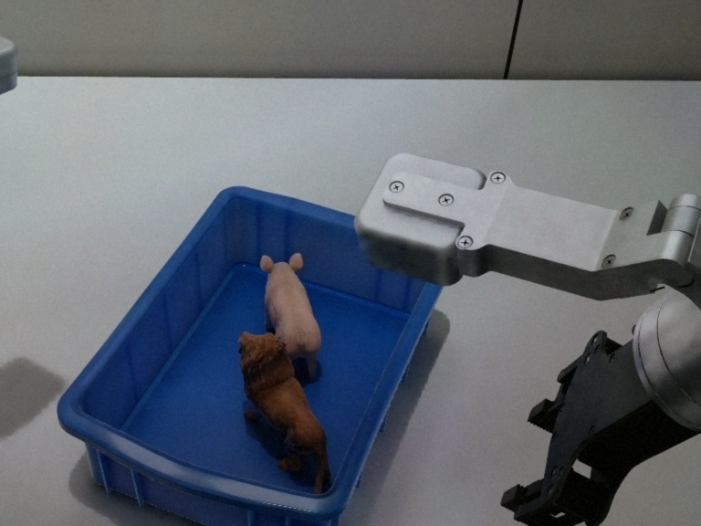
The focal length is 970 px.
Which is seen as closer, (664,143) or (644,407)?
(644,407)

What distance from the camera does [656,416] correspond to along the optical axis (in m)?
0.374

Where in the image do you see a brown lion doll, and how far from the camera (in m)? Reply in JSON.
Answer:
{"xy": [275, 400], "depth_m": 0.601}

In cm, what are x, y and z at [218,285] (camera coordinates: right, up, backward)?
(-10.0, -1.7, -73.4)

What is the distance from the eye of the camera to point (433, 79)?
989 millimetres

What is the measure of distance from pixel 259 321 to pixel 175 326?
0.068m

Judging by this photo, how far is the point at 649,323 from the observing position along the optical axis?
360 millimetres

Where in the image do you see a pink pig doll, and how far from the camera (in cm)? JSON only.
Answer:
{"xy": [282, 282], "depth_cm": 68.2}

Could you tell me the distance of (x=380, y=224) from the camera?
1.185 feet

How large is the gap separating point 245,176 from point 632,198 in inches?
13.57

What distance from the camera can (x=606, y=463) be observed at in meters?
0.435

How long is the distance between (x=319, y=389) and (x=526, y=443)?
14.5 cm

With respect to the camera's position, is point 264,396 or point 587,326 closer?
point 264,396

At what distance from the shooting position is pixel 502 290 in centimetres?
76.4

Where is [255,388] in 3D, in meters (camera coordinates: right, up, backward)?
(-0.059, -0.078, -0.604)

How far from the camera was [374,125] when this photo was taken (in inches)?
36.26

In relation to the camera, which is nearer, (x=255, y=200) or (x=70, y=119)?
(x=255, y=200)

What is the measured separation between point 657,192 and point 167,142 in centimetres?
44.4

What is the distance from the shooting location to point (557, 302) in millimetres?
758
